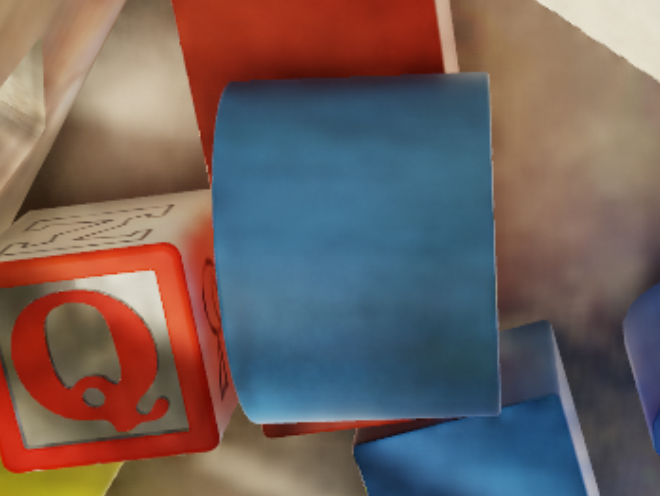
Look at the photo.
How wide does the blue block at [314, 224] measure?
31 millimetres
